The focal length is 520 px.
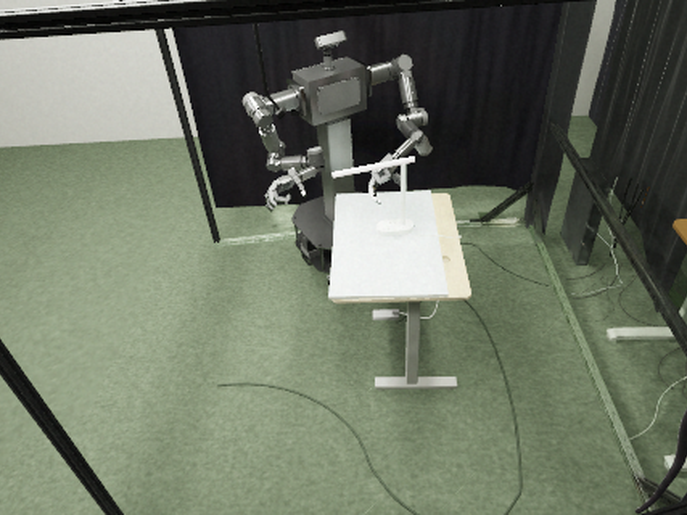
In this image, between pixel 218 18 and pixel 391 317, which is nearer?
pixel 218 18

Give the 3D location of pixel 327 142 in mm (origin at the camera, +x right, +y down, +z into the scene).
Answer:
(-83, -598, 2725)

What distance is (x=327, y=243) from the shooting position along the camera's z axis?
293.8cm

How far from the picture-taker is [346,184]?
2.920 m

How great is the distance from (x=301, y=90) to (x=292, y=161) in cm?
34.4

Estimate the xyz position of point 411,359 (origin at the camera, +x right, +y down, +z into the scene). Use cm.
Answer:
(32.0, 48.4, 249.9)

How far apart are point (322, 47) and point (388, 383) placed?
164.3 cm

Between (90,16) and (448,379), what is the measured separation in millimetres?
2235

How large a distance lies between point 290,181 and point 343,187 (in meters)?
0.527

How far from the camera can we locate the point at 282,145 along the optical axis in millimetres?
2709

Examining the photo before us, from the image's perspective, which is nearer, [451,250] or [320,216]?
[451,250]

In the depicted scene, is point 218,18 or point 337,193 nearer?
point 218,18

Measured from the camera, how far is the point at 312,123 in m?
2.581

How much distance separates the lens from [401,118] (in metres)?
2.688

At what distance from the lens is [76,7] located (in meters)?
0.890

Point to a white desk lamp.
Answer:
(391,229)

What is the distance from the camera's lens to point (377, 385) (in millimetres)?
2624

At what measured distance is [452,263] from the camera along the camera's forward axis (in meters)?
2.357
